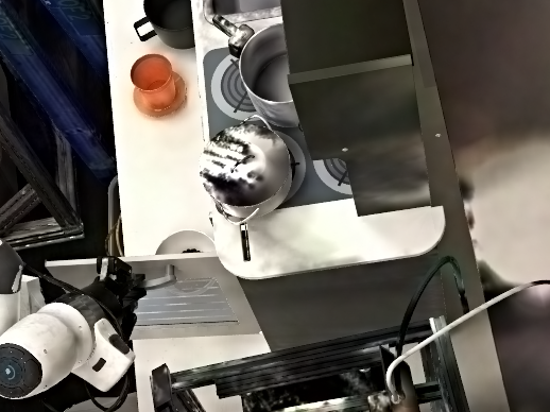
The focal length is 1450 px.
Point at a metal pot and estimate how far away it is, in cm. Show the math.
Position in the image: (257, 171)
Endpoints: (198, 165), (289, 165)
Apparent size = 289 − 198 = 91 px
Real size ≈ 12.1 cm
Depth = focal length × real size ÷ apparent size = 1450 × 12.1 ÷ 91 = 192.8 cm
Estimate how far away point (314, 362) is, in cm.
184.1
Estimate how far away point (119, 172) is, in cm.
257.7
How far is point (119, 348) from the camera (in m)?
1.830
